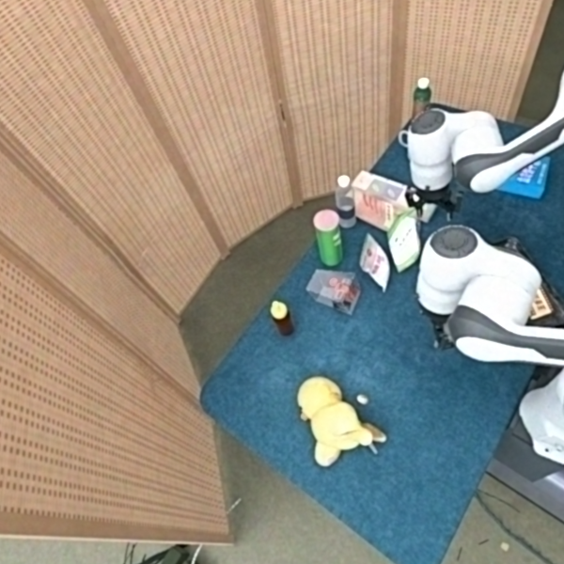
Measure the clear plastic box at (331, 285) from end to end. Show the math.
Actual size ≈ 15.0 cm
Edges: (312, 278), (358, 296)
Size in pixels = √((358 − 312)² + (296 − 278)²) = 49 px
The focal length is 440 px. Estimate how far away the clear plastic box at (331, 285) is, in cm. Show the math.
Distance from the camera = focal length × actual size / size in pixels = 440 × 15.0 / 49 = 134.7 cm
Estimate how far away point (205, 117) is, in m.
1.812
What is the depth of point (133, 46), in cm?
146.8
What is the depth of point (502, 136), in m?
1.573
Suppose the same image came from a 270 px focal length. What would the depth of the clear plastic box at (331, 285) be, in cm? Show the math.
Distance from the camera = focal length × actual size / size in pixels = 270 × 15.0 / 49 = 82.7 cm
